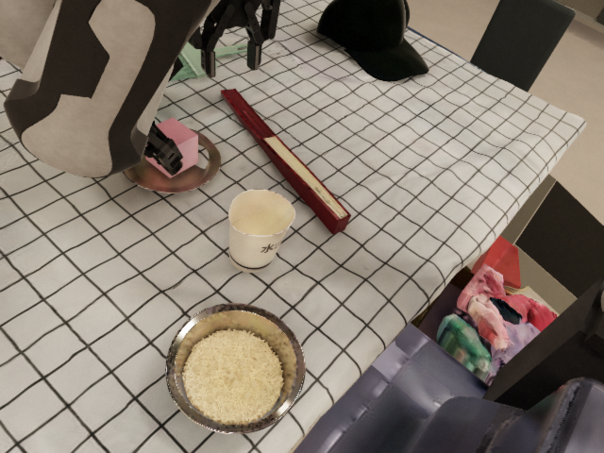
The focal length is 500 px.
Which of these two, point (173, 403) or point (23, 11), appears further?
point (173, 403)

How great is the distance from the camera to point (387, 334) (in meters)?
0.589

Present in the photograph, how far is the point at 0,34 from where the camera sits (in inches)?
15.31

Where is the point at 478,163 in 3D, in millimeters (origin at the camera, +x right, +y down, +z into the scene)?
(293, -105, 835)

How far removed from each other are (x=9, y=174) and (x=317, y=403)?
470 millimetres

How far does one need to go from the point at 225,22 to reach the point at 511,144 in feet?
1.785

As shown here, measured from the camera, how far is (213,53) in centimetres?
68.6

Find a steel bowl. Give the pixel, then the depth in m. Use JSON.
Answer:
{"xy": [240, 319], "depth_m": 0.529}

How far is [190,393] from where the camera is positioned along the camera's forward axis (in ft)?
1.562

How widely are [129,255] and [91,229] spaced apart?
60 millimetres

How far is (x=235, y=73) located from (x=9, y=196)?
430mm

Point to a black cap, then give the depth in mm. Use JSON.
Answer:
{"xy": [377, 35], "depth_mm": 967}

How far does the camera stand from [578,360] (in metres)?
0.677

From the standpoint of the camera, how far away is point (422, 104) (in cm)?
93.1

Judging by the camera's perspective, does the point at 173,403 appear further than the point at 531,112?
No

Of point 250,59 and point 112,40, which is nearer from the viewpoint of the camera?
point 112,40

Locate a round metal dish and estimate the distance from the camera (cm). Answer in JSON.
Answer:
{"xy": [201, 176], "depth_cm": 69.5}

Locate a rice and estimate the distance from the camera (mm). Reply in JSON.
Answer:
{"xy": [239, 377], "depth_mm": 498}

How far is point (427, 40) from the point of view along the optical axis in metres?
1.110

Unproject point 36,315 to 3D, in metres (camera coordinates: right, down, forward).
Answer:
(-0.275, 0.092, 0.518)

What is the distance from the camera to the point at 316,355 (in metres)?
0.546

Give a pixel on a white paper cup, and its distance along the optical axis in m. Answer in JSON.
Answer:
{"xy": [260, 219], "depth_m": 0.615}
